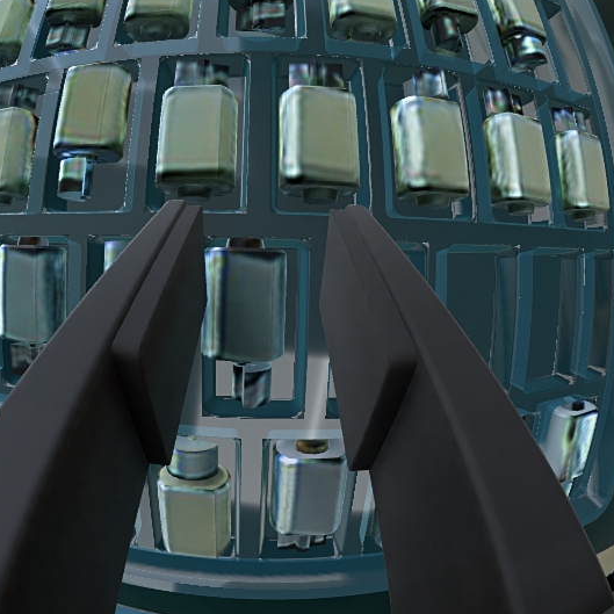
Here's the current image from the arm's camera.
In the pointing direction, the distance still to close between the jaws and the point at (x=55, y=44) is 2 in.
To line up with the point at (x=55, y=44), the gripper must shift left.
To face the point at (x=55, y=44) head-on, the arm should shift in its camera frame up.
